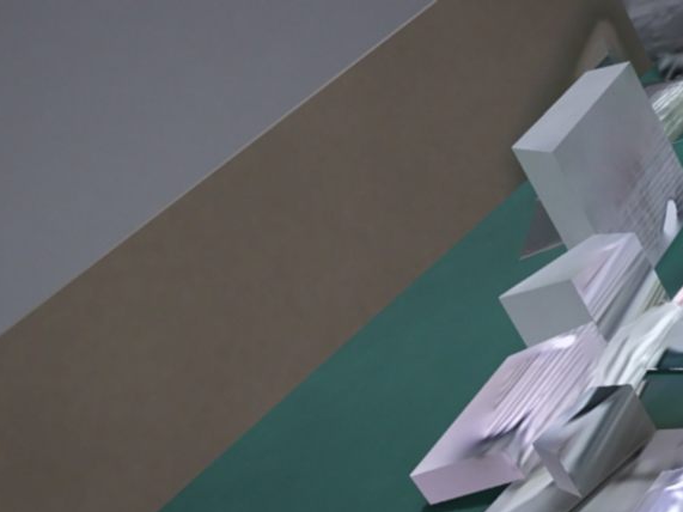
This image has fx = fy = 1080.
Query: Length of the grey box at x=620, y=415 (longest side)? I need it in metres.
Result: 0.14 m.
Query: Work out how far the pale pinkish block at x=526, y=407 is from the camera's viewpoint. I need it in metres.
Result: 1.38 m.
Query: Am I right that the grey box at x=620, y=415 is wider than 0.04 m?
Result: Yes.
